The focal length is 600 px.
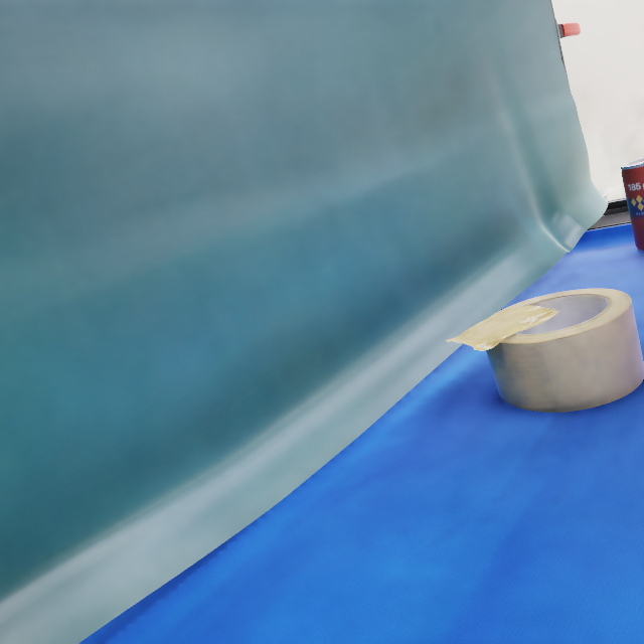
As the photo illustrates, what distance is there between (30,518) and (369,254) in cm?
35.4

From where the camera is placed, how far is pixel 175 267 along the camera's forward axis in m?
0.42

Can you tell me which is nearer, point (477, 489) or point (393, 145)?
point (477, 489)

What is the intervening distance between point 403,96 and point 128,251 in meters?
0.37

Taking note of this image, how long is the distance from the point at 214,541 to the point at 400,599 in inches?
5.46

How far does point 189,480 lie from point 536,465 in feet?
0.73

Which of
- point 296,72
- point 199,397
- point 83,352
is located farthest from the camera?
point 296,72

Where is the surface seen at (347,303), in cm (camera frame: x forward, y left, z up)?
(53.2, -2.3, 1.7)

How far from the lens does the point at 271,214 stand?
0.48 metres

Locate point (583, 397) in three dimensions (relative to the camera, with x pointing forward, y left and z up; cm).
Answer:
(40.8, -17.9, -5.2)

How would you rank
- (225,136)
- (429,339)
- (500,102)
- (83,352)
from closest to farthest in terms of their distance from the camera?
(83,352)
(225,136)
(429,339)
(500,102)

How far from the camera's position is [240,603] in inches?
13.00

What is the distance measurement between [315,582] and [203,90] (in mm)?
352

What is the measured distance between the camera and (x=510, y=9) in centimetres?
81.8

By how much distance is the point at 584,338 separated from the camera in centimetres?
39.7

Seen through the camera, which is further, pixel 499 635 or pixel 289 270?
pixel 289 270

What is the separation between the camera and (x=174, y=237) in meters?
0.42

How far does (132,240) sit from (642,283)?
0.51 meters

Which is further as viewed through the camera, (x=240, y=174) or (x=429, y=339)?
(x=429, y=339)

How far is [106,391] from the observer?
37.2 centimetres

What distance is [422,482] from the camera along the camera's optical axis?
1.277 feet

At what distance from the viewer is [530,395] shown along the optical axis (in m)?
0.43

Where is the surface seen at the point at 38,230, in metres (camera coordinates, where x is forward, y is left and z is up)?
(0.357, 0.170, 0.055)
